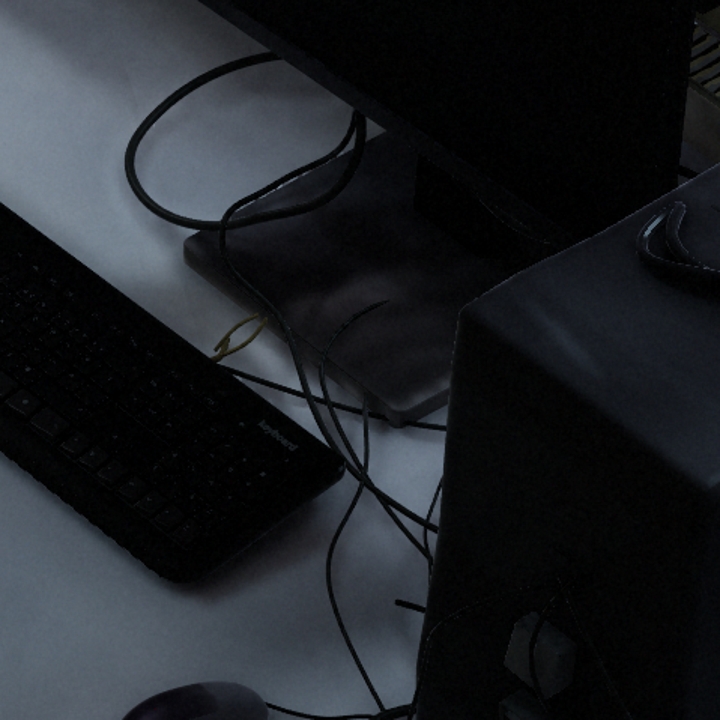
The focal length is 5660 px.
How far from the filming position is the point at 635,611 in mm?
3398

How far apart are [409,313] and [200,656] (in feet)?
1.21

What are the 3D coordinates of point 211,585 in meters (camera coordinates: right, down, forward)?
(-0.103, 0.156, 3.916)

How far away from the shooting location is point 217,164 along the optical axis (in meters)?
4.25

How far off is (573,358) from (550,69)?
0.49 m

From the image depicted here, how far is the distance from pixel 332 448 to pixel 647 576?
0.67 metres

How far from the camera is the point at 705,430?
10.940ft

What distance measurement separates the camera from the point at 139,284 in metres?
4.14

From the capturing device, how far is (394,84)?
3.97 m

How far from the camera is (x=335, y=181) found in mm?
4214

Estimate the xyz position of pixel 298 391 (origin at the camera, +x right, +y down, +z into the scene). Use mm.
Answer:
(-44, 23, 4056)

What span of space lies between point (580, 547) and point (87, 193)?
903mm

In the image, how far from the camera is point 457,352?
3.42 meters

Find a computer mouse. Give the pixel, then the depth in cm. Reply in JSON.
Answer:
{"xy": [199, 716], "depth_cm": 376.9}

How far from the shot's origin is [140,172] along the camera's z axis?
4237mm
